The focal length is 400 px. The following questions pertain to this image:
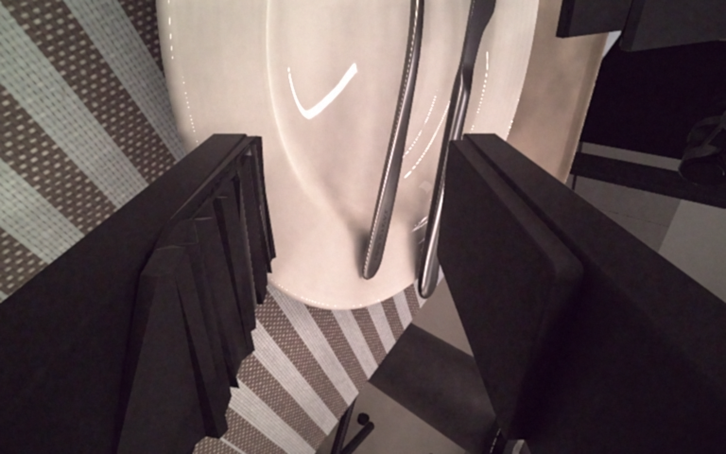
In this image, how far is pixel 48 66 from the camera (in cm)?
9.5

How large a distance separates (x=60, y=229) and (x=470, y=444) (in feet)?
1.982

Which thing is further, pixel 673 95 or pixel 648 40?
pixel 673 95

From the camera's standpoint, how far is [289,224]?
0.413ft

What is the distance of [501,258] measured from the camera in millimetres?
51

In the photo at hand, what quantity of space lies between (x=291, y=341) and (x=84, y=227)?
11.4 centimetres

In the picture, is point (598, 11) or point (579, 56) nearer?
point (598, 11)

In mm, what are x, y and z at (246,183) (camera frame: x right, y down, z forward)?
(-19, -7, 65)

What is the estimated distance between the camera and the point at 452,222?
0.076m

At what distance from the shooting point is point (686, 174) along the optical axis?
1.799 feet

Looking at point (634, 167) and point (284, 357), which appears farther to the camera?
point (634, 167)

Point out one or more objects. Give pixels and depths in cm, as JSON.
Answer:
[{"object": "silver fork", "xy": [374, 243], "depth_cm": 15.9}]

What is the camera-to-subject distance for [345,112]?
0.523 ft

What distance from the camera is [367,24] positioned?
15.3 centimetres

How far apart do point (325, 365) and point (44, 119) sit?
18.2 cm

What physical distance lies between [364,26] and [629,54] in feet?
4.685

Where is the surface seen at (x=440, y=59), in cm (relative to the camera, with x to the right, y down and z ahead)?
(4.0, -8.7, 20.4)

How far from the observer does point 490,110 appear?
0.222 m
